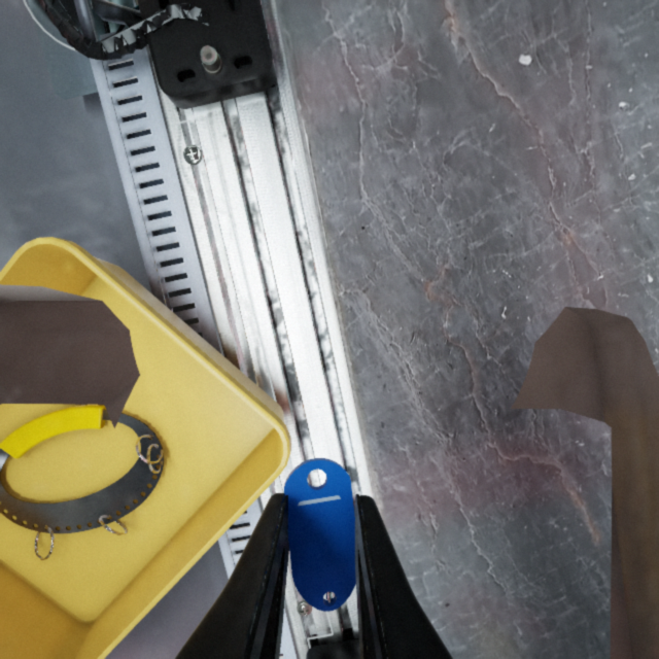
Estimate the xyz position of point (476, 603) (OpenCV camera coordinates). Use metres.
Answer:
(0.118, 0.221, 0.259)

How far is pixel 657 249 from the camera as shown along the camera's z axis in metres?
0.23

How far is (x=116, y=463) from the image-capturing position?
243 millimetres

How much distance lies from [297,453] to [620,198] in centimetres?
29.3

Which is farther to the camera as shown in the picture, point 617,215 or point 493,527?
point 493,527

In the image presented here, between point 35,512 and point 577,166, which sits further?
point 35,512

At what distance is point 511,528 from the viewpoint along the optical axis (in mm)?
251

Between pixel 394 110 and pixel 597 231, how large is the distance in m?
0.16

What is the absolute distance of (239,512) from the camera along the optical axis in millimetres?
192

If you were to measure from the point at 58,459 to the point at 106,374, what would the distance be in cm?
31.4

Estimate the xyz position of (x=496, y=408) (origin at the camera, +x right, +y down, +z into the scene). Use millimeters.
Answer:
(124, 59, 239)

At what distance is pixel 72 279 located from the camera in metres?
0.21

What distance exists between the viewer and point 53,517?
24.4 cm

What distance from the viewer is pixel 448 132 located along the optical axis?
21.6 centimetres

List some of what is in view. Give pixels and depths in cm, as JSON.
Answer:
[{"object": "blue key tag", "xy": [315, 559], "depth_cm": 10.3}, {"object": "keyring", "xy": [39, 430], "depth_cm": 23.3}]

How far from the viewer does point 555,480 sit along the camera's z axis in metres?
0.25

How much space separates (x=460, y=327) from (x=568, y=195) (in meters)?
0.12

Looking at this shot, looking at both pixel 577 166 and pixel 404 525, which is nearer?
pixel 577 166
